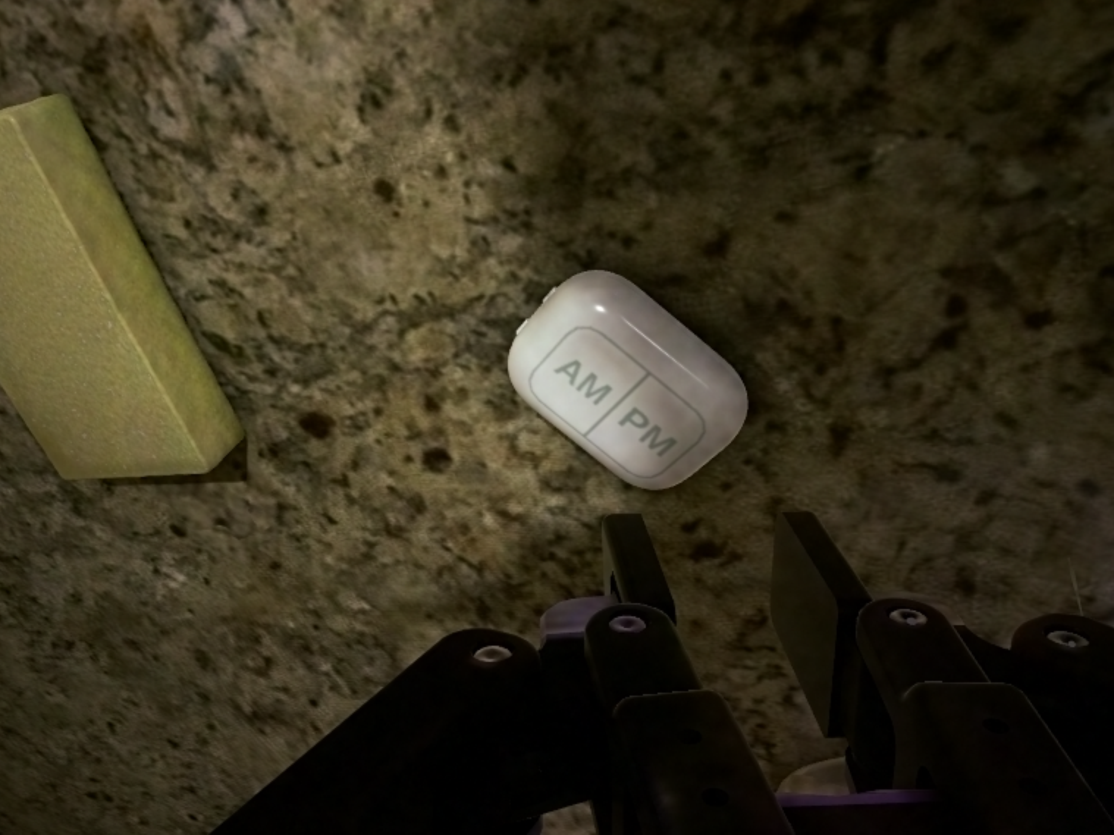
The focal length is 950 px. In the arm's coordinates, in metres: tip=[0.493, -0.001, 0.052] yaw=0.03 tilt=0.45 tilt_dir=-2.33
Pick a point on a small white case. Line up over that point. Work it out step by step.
Small white case: pixel (617, 351)
Spot straight below the gripper: (762, 335)
Error right in the picture ~ -0.033 m
Error up in the picture ~ 0.002 m
Picture right, in the arm's axes = (cos(yaw), sin(yaw)) = (cos(0.03), sin(0.03)) = (1.000, 0.030)
Picture up, in the arm's axes = (-sin(yaw), cos(yaw)) = (-0.030, 1.000)
Move = error right * picture right + error up * picture up = -0.033 * (1.000, 0.030) + 0.002 * (-0.030, 1.000) = (-0.033, 0.001) m
Target = tip + move = (0.493, -0.001) + (-0.033, 0.001) = (0.460, 0.000) m
Distance to move = sqrt((-0.033)**2 + 0.001**2) = 0.033 m
Lined up before the move (within 0.02 m)? 0.033 >= 0.02, so no
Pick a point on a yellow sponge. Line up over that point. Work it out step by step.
Yellow sponge: pixel (46, 236)
Spot straight below the gripper: (762, 335)
Error right in the picture ~ -0.197 m
Error up in the picture ~ 0.010 m
Picture right, in the arm's axes = (cos(yaw), sin(yaw)) = (cos(0.03), sin(0.03)) = (1.000, 0.030)
Picture up, in the arm's axes = (-sin(yaw), cos(yaw)) = (-0.030, 1.000)
Move = error right * picture right + error up * picture up = -0.197 * (1.000, 0.030) + 0.010 * (-0.030, 1.000) = (-0.197, 0.004) m
Target = tip + move = (0.493, -0.001) + (-0.197, 0.004) = (0.296, 0.003) m
Distance to move = sqrt((-0.197)**2 + 0.004**2) = 0.197 m
Lined up before the move (within 0.02 m)? 0.197 >= 0.02, so no
